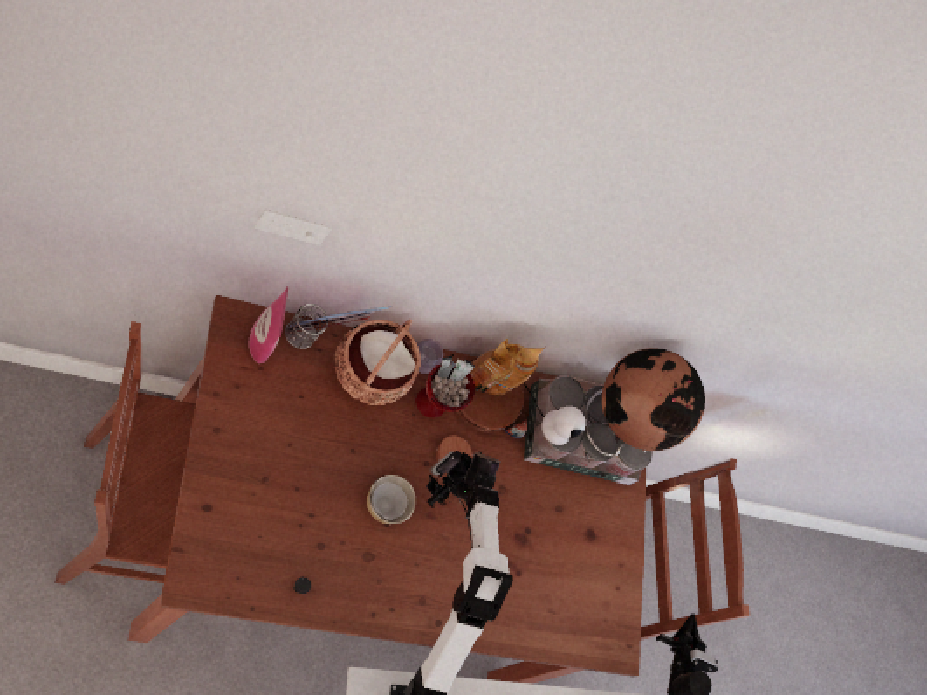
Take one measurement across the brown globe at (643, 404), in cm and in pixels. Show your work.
Real span ≈ 23.9 cm
Edges: (636, 351), (650, 450)
Span in pixels = √((650 - 636)² + (450 - 351)²) = 100 px
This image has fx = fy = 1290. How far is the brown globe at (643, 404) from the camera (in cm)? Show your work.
Depth = focal length · real span / span in pixels = 1290 · 23.9 / 100 = 308.3 cm
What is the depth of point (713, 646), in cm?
418.7
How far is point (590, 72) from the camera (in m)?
2.154
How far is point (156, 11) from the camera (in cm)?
207.9
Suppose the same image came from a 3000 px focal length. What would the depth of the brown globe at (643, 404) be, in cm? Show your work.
Depth = focal length · real span / span in pixels = 3000 · 23.9 / 100 = 717.0 cm
